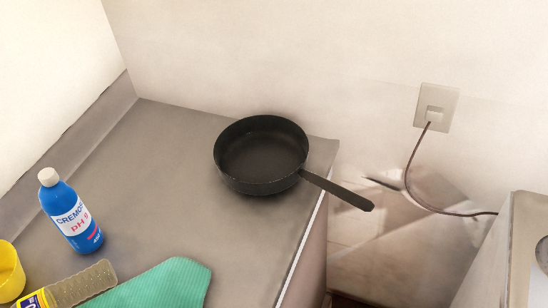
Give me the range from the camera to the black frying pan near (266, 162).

1.066m

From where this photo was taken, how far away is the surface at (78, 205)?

0.854m

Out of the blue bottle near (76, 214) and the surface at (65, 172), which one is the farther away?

The surface at (65, 172)

